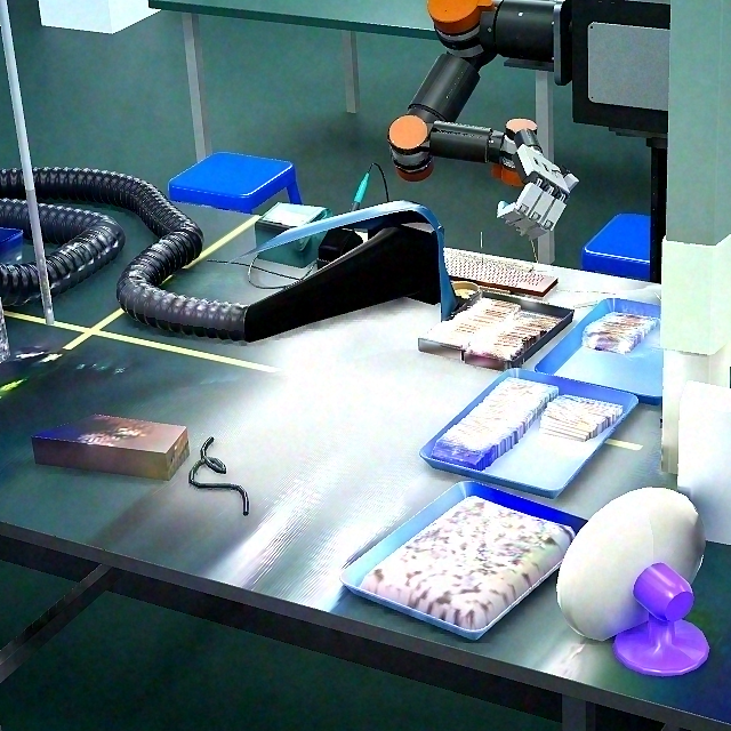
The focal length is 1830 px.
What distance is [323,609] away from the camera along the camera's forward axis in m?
2.805

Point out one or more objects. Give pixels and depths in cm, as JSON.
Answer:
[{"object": "blue tray", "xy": [589, 363], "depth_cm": 346.7}, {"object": "blue curved band", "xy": [442, 291], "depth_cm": 363.2}]

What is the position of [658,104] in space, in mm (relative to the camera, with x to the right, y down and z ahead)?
(611, -544, 3812)

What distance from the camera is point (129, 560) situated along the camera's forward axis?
9.748 ft

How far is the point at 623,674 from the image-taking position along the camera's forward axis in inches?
103.13

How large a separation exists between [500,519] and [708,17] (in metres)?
0.847

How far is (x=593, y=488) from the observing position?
10.083ft

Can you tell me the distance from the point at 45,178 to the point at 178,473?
1.371 m

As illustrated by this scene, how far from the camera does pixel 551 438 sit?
322.6 cm

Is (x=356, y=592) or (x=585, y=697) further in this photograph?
(x=356, y=592)

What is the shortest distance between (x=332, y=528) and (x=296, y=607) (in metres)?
0.216

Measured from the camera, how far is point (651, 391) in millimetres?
3357

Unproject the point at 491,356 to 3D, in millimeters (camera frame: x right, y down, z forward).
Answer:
(239, -16, 3463)

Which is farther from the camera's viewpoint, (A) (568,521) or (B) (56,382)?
(B) (56,382)

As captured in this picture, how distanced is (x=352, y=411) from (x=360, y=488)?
27.2 centimetres

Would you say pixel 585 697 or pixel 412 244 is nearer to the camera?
pixel 585 697

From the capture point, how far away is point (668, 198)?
2877 millimetres

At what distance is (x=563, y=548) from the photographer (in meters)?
2.885
